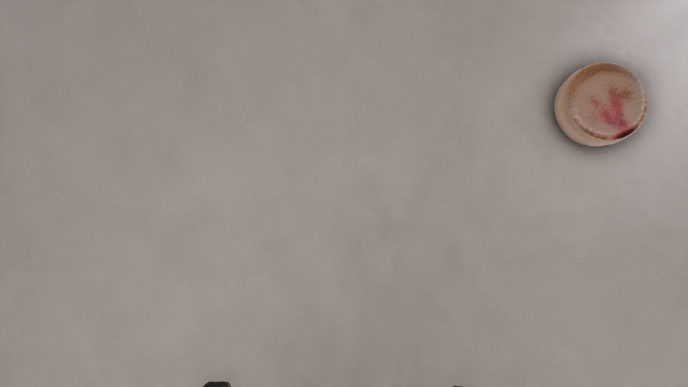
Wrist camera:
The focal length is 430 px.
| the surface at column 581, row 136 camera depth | 13.8 cm. |
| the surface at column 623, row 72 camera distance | 13.7 cm. |
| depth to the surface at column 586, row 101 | 13.6 cm. |
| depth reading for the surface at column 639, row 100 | 13.6 cm. |
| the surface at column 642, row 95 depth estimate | 13.6 cm. |
